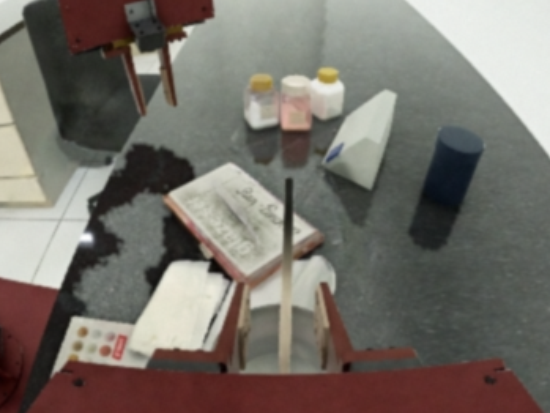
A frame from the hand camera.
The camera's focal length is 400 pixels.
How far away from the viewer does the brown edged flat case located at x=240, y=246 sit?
361 mm

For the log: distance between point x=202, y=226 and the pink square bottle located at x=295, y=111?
211 mm

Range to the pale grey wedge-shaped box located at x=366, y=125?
432 mm

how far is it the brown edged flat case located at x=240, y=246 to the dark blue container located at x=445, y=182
226 mm

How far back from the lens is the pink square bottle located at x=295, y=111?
503 mm

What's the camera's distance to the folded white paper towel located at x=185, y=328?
297 mm

